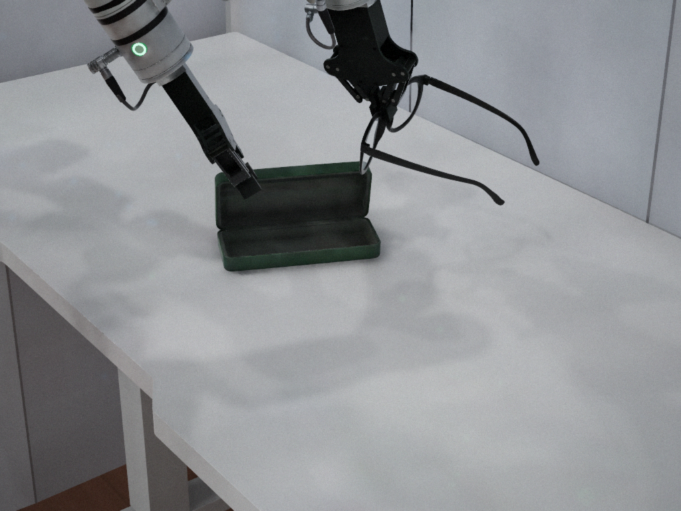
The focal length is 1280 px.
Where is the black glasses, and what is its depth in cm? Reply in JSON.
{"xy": [375, 124], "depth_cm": 124.1}
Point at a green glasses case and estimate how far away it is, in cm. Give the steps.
Position in the image: (323, 228)
Edges: (216, 222), (369, 209)
Span in the image = √((369 − 216)² + (222 − 209)²) = 154 px
Physical span ≈ 16.1 cm
Depth = focal length × physical span / span in the image = 1280 × 16.1 / 154 = 133.8 cm
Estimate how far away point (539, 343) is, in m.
1.157
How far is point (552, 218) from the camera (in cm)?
138.4
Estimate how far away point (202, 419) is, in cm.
105.1
